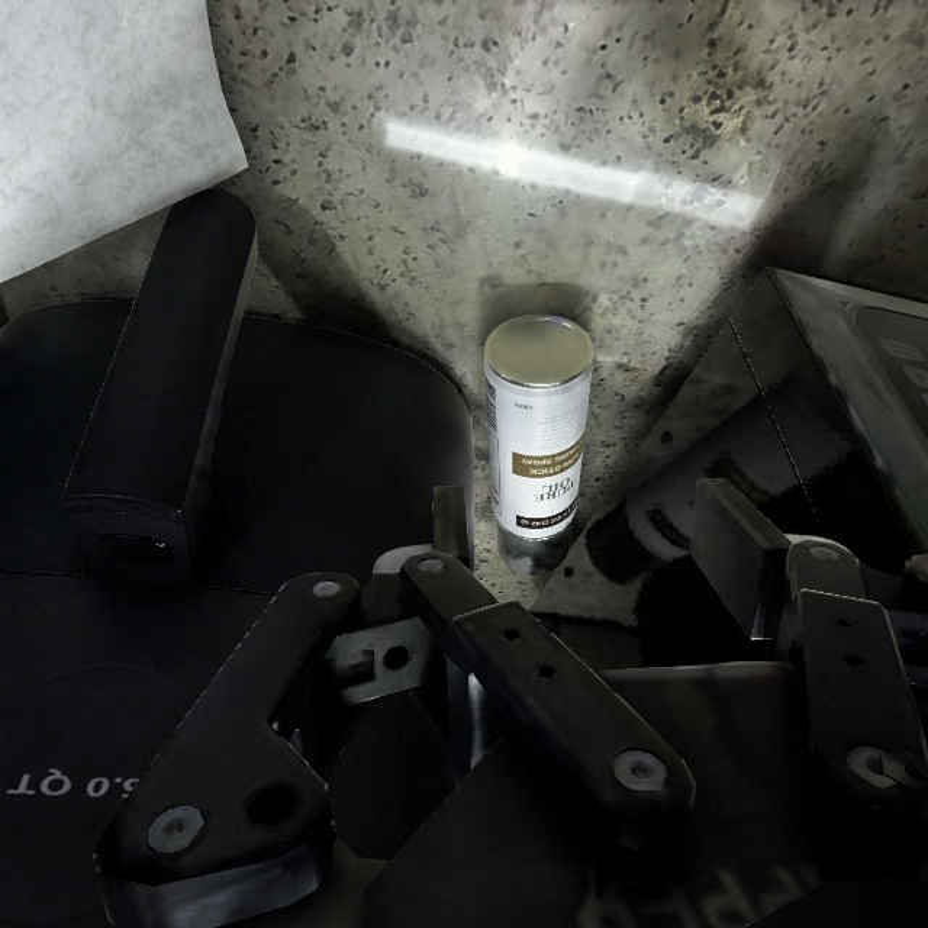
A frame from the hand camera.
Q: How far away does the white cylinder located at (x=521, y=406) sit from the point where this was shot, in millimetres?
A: 305
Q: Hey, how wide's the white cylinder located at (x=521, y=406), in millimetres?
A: 49
